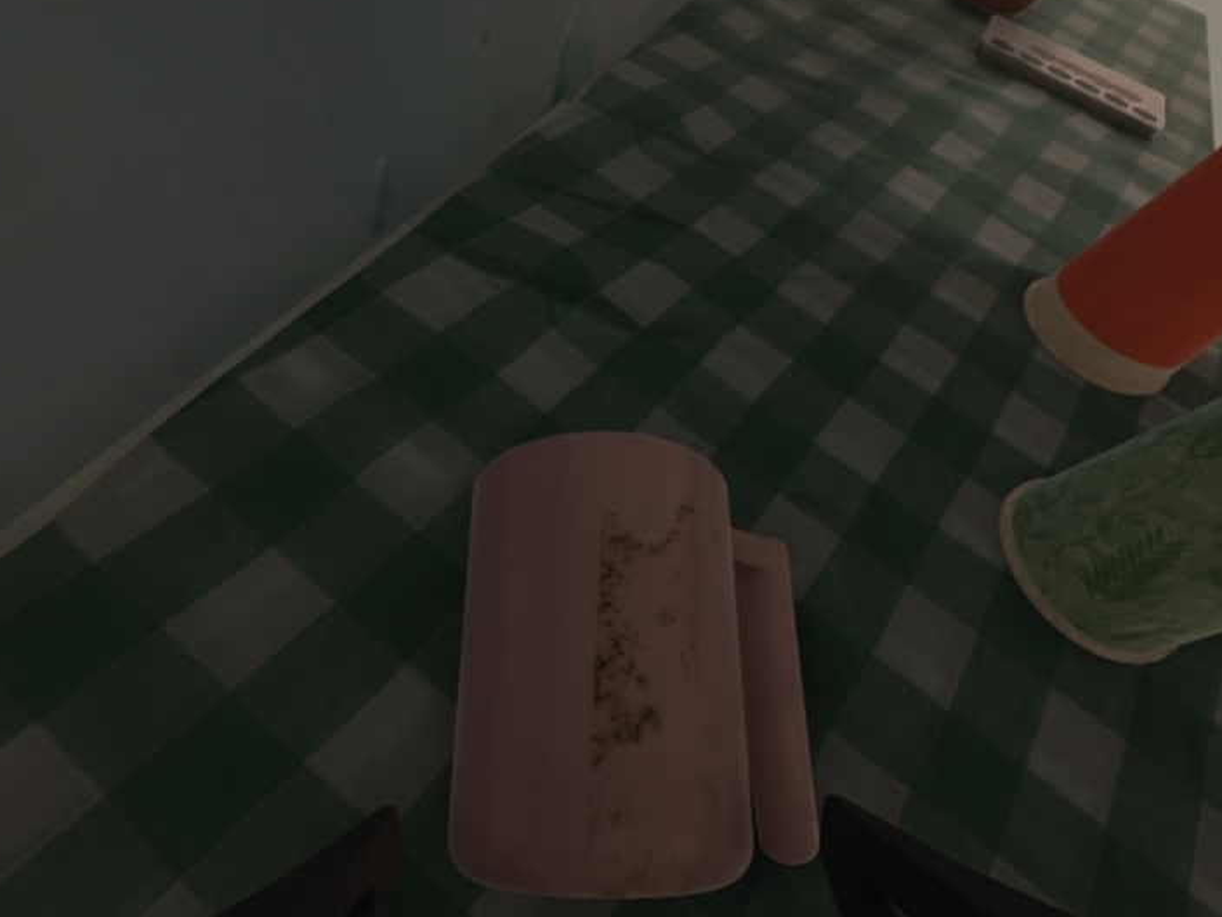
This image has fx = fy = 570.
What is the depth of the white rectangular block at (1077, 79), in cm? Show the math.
Physical size ≈ 15.9 cm
Edge pixels: (982, 33), (1164, 122)
Size in pixels = √((1164 - 982)² + (122 - 33)²) = 203 px
Distance from the camera = focal length × physical size / size in pixels = 570 × 15.9 / 203 = 44.6 cm
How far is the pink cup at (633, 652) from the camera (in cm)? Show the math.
Physical size ≈ 9.6 cm
Edge pixels: (633, 434), (633, 897)
Size in pixels = 897 - 434 = 463 px
Distance from the camera = focal length × physical size / size in pixels = 570 × 9.6 / 463 = 11.8 cm
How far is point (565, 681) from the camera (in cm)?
11.6
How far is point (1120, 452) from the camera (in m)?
0.21
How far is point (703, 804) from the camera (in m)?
0.11
